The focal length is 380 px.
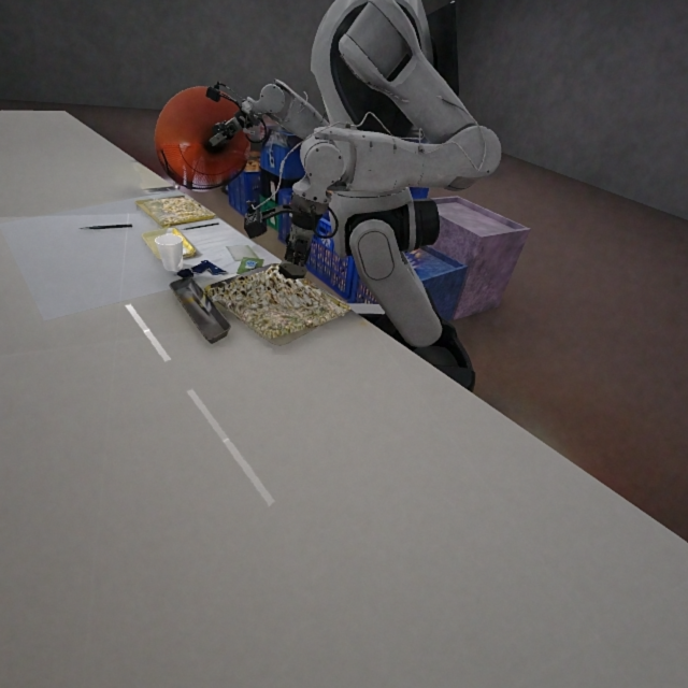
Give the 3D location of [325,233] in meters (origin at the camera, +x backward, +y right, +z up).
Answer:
(-2.483, -0.122, 0.716)

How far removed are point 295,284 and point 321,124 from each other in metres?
0.64

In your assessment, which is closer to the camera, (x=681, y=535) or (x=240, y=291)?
(x=240, y=291)

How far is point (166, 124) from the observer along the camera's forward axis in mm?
1500

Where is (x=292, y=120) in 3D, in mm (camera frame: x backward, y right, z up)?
(-1249, -167, 729)

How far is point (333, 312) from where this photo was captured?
3.071 ft

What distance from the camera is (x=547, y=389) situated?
1940 millimetres

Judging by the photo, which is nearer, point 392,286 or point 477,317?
point 392,286

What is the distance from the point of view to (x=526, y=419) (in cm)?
175.4

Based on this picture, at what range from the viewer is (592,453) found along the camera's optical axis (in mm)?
1640

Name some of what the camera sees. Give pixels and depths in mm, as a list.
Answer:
- yellow rimmed tray (142, 206): 1370 mm
- white cup (171, 248): 991 mm
- grey tray (185, 288): 972 mm

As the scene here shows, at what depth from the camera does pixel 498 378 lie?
196.5cm

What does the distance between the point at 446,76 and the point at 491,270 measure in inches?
59.01

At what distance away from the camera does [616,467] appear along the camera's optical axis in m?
1.59

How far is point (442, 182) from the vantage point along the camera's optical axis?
783 millimetres

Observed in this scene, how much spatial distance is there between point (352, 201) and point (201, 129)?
0.92 metres

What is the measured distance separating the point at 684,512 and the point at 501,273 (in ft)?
4.71

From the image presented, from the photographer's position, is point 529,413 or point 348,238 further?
point 529,413
